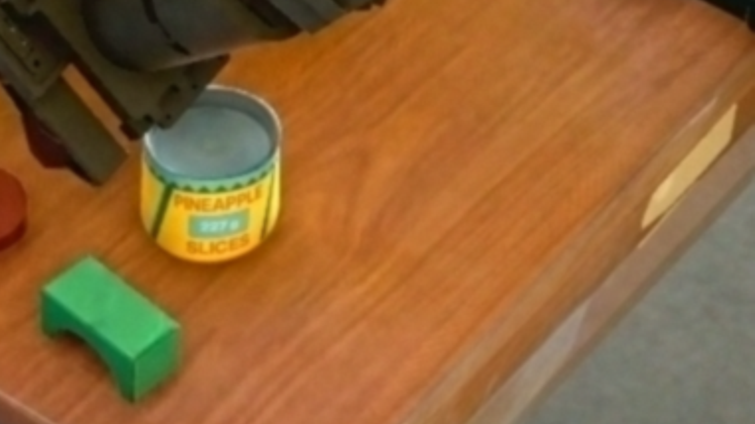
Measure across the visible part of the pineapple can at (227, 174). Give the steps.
Real span ~ 6.3 cm
Edges: (142, 172), (279, 176)
Span in pixels = sqrt((279 - 142)**2 + (176 - 172)**2) = 137 px
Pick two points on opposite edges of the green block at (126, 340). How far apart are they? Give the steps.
Real span ~ 6.7 cm
Edges: (51, 281), (168, 374)
Span in pixels = sqrt((168 - 51)**2 + (374 - 281)**2) = 149 px
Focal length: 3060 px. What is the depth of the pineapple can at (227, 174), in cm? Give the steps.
Depth = focal length * real span / span in pixels = 3060 * 6.3 / 137 = 140.7 cm
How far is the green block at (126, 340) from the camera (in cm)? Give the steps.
Depth = focal length * real span / span in pixels = 3060 * 6.7 / 149 = 137.6 cm
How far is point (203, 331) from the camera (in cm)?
139.8
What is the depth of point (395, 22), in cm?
154.3
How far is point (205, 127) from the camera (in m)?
1.428
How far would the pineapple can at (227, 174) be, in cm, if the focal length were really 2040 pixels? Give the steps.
Depth = focal length * real span / span in pixels = 2040 * 6.3 / 137 = 93.8 cm
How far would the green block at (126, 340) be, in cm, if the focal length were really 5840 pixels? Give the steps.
Depth = focal length * real span / span in pixels = 5840 * 6.7 / 149 = 262.6 cm
